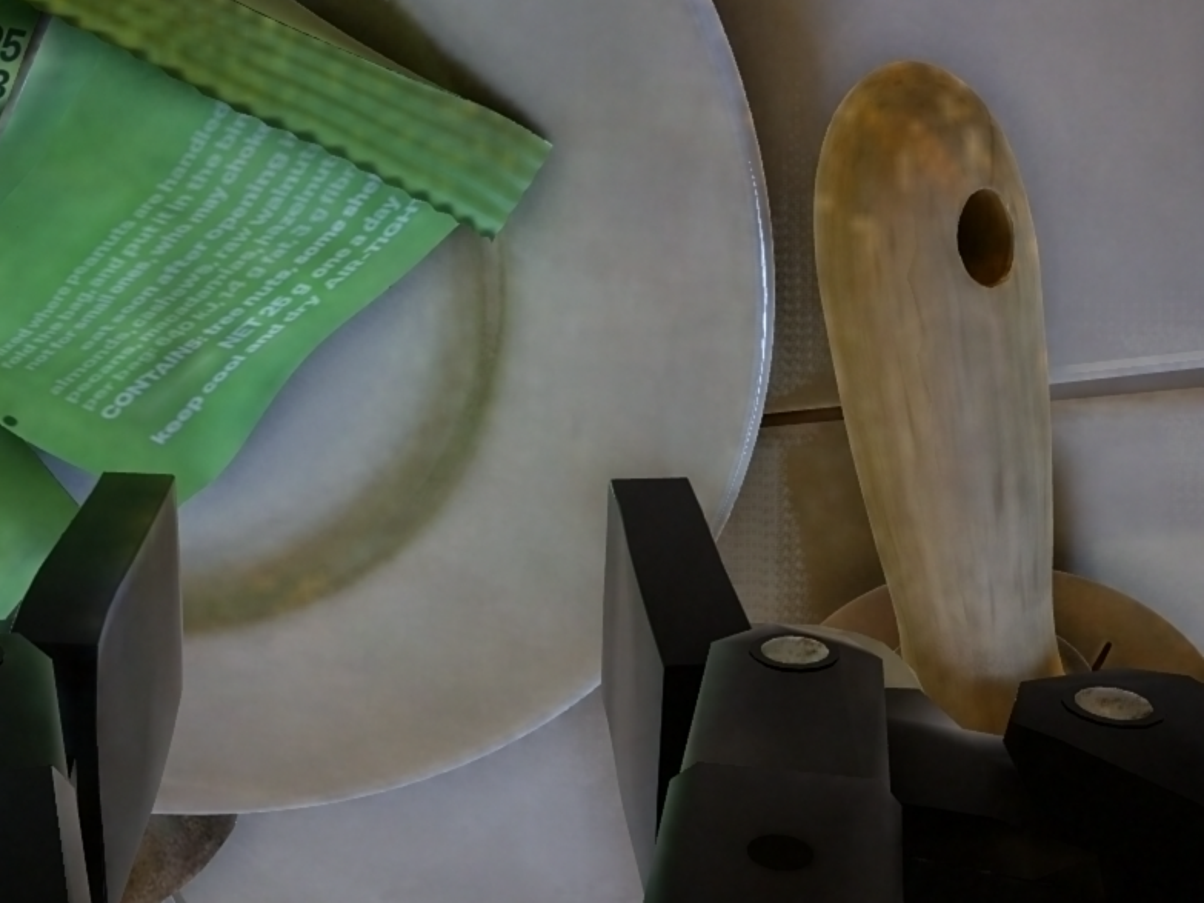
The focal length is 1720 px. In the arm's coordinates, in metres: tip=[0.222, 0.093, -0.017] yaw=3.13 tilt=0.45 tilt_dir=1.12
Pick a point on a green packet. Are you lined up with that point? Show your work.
Green packet: at (68, 257)
Where the gripper would land: (494, 212)
Gap right in the image ~ -0.046 m
Gap up in the image ~ 0.001 m
Image right, in the arm's axes = (cos(yaw), sin(yaw)) = (cos(3.13), sin(3.13)) = (-1.000, 0.012)
Image up, in the arm's axes = (-sin(yaw), cos(yaw)) = (-0.012, -1.000)
Move = gap right * image right + gap up * image up = -0.046 * (-1.000, 0.012) + 0.001 * (-0.012, -1.000) = (0.046, -0.002) m
Goal = tip + move = (0.222, 0.093) + (0.046, -0.002) = (0.268, 0.091) m
Distance to move = sqrt(0.046**2 + (-0.002)**2) = 0.046 m
Lined up (within 0.02 m)? 0.046 >= 0.02, so no
